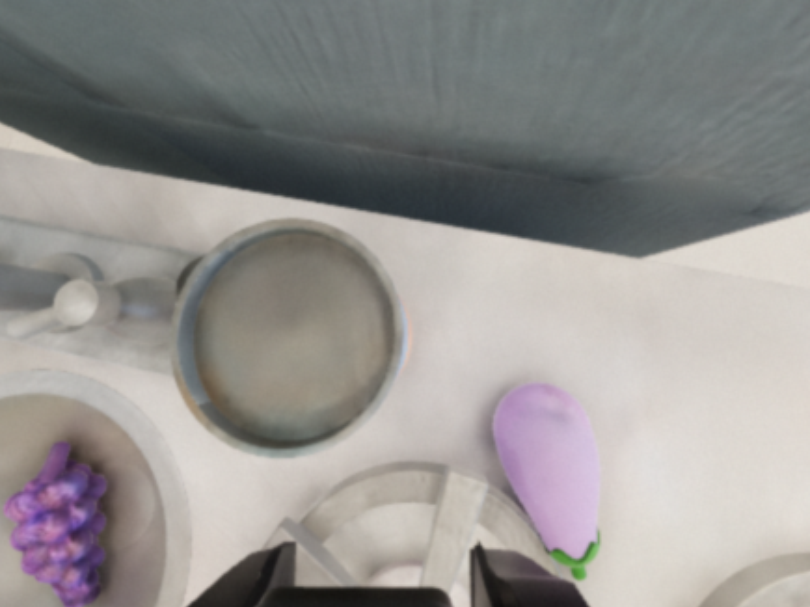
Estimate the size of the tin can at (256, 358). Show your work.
True size ≈ 6.5 cm
Endpoints: (186, 405), (386, 272)
Size in the image = √((386 - 186)² + (405 - 272)²) = 240 px
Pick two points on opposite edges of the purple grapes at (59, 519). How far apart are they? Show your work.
True size ≈ 5.7 cm
Endpoints: (23, 488), (104, 558)
Size in the image = √((104 - 23)² + (558 - 488)²) = 107 px
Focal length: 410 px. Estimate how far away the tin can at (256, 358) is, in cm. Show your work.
Depth = focal length × true size / size in the image = 410 × 6.5 / 240 = 11.1 cm
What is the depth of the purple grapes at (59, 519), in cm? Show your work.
Depth = focal length × true size / size in the image = 410 × 5.7 / 107 = 21.8 cm
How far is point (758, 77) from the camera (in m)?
0.136
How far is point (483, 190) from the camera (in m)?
0.307
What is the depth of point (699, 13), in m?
0.116
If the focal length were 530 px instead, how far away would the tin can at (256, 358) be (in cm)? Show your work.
Depth = focal length × true size / size in the image = 530 × 6.5 / 240 = 14.4 cm
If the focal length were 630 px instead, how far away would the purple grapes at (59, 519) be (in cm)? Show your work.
Depth = focal length × true size / size in the image = 630 × 5.7 / 107 = 33.6 cm
